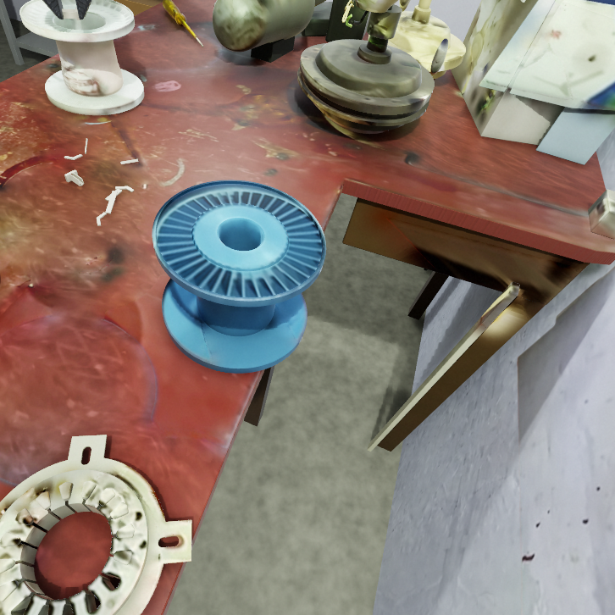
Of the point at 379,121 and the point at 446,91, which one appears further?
the point at 446,91

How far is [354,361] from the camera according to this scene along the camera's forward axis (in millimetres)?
1272

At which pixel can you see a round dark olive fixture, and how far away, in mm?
(371, 104), 559 mm

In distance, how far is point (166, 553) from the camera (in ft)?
0.759

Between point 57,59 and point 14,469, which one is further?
point 57,59

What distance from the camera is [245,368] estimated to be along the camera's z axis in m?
0.330

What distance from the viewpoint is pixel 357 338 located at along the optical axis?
1331 mm

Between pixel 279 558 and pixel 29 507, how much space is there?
80.9 cm

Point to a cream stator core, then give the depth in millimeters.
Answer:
(129, 500), 238 millimeters

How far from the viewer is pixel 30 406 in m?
0.283

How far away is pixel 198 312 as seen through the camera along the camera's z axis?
1.158 ft

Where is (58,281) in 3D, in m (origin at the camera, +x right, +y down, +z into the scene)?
(-0.235, -0.024, 0.359)

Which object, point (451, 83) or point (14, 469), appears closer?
point (14, 469)

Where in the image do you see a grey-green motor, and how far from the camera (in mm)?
[257,19], 626 mm

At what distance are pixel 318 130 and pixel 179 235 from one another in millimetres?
401

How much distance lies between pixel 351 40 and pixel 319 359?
829mm

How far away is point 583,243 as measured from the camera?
55.1 cm

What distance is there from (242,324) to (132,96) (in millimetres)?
436

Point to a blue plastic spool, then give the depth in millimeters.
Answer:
[256,288], 275 millimeters

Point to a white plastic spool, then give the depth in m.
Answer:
(96,66), 0.524 m

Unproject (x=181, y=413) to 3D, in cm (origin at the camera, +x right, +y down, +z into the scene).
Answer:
(-10.0, 8.4, 30.4)

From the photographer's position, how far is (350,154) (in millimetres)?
590
